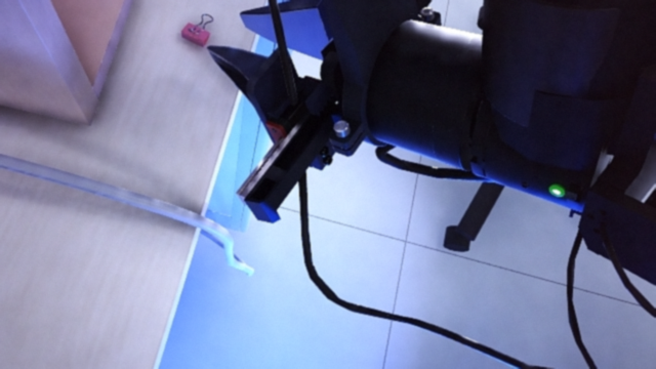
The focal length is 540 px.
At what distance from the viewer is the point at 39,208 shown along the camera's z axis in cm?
29.1

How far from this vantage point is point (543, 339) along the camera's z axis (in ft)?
3.677

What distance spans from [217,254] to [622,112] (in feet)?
3.093

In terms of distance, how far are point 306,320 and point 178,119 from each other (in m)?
0.779

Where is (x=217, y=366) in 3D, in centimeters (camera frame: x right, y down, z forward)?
(-20.2, 33.4, 98.2)

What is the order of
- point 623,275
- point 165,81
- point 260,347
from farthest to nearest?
point 260,347, point 165,81, point 623,275

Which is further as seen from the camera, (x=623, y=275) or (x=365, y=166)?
(x=365, y=166)

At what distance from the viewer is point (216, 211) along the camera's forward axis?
0.952 meters

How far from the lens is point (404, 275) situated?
110.3 cm

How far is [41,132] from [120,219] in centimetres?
6.8

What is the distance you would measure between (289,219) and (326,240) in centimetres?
8.6

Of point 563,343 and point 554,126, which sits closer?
point 554,126

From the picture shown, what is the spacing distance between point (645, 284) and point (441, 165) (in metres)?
0.535

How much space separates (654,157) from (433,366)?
0.958 m

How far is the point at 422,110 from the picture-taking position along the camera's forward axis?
0.710ft

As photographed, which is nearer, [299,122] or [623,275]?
[623,275]

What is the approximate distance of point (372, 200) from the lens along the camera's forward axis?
1.138m

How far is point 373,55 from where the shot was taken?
22.4 cm

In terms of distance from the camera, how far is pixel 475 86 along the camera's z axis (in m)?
0.205

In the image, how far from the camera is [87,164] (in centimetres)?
30.3

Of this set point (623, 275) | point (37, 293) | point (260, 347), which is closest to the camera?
point (623, 275)

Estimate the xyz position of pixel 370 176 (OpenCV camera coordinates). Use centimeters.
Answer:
(9.2, -1.7, 115.4)

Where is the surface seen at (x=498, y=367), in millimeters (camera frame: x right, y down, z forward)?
(346, 371, 1084)
